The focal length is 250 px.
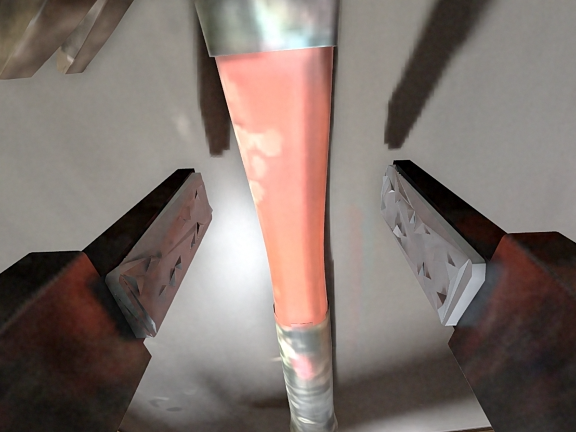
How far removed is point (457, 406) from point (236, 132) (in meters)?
0.258

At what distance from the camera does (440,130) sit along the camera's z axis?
79mm

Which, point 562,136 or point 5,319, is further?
point 562,136

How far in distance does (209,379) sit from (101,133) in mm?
157

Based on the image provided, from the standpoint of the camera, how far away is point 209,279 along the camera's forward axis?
117 mm

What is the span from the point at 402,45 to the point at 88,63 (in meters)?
0.084

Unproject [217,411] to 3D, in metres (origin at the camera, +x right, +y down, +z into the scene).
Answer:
(-0.053, 0.149, 0.194)

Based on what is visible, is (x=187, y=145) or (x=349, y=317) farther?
(x=349, y=317)

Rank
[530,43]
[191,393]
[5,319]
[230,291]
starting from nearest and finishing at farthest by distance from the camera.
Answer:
[5,319]
[530,43]
[230,291]
[191,393]

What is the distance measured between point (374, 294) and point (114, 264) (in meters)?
0.112

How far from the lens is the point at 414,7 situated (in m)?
0.063

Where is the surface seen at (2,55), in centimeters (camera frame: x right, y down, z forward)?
(-5.4, -3.0, 5.0)

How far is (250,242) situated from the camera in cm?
10.5

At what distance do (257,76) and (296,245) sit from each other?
47 mm

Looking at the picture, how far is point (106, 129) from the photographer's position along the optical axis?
81mm

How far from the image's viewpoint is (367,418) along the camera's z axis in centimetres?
20.3

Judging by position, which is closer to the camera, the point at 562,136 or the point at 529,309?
the point at 529,309

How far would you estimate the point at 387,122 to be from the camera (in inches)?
3.08

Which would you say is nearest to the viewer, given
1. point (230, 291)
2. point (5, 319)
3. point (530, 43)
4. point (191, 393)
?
point (5, 319)

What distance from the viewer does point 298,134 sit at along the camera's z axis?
61mm

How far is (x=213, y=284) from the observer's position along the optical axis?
0.388 ft

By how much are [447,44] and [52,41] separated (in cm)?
9.3

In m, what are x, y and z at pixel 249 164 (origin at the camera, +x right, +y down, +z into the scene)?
(-0.010, -0.014, 0.068)
